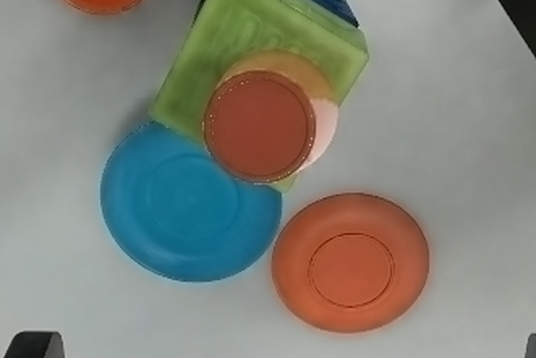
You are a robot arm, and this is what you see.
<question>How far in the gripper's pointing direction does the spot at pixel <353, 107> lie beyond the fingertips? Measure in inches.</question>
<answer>Around 13.9 inches.</answer>
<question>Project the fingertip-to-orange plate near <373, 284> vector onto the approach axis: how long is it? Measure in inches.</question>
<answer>Around 13.5 inches.</answer>
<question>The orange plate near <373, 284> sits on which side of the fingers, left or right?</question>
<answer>Right.</answer>
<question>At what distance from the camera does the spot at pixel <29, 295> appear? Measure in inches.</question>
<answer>Around 22.1 inches.</answer>
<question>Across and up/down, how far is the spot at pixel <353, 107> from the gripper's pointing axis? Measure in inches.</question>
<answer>Right by 1.6 inches; down by 3.2 inches.</answer>
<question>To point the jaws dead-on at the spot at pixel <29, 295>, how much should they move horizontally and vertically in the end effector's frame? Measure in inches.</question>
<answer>Left by 6.2 inches; down by 7.9 inches.</answer>
